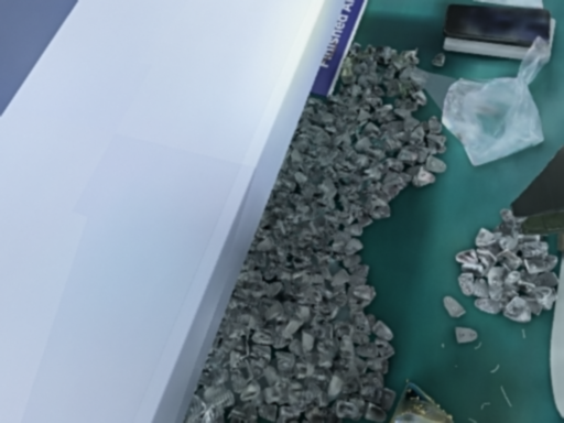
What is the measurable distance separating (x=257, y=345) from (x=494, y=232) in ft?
1.17

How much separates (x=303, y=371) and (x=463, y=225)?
296mm

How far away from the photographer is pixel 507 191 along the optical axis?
503 mm

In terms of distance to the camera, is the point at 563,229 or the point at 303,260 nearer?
the point at 563,229

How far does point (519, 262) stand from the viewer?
0.46m

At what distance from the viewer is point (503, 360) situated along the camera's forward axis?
1.419ft

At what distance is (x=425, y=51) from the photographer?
612mm

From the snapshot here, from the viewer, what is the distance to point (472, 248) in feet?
1.59

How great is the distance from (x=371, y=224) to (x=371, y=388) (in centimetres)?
21.8

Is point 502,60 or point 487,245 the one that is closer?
point 487,245

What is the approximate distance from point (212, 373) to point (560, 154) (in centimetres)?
45.5

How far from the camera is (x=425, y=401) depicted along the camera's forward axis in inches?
15.86

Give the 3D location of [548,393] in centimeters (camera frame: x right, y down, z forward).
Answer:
(30.9, 21.2, 41.3)

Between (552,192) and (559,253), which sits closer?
(552,192)

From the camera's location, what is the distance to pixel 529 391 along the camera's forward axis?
16.42 inches

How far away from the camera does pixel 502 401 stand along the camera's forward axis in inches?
16.47

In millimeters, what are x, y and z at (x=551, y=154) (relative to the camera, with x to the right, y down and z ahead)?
(387, -81, 510)
